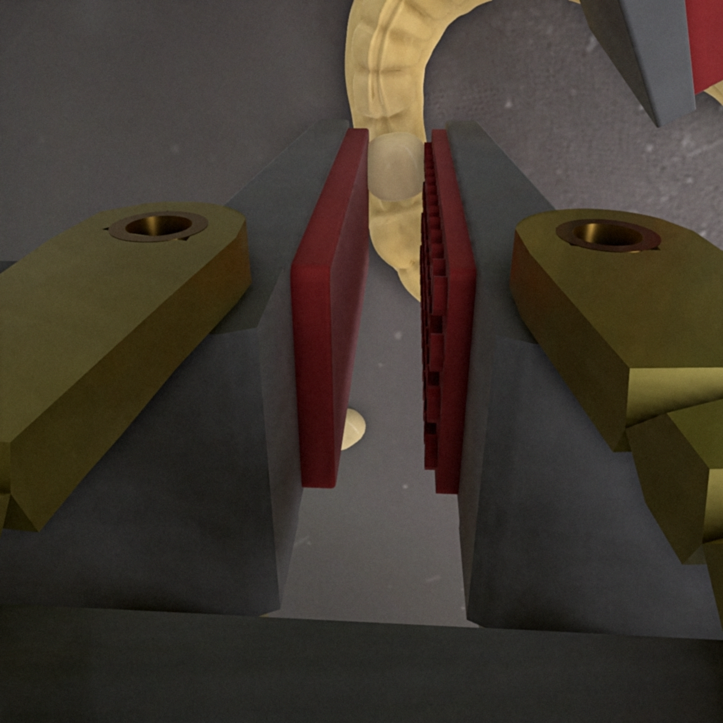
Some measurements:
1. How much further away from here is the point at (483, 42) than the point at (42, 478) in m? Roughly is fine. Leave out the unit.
0.09
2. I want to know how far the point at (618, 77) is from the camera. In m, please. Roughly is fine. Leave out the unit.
0.11
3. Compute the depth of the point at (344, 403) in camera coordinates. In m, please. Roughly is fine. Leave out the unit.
0.07
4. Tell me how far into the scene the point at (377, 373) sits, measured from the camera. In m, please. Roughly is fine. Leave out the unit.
0.14
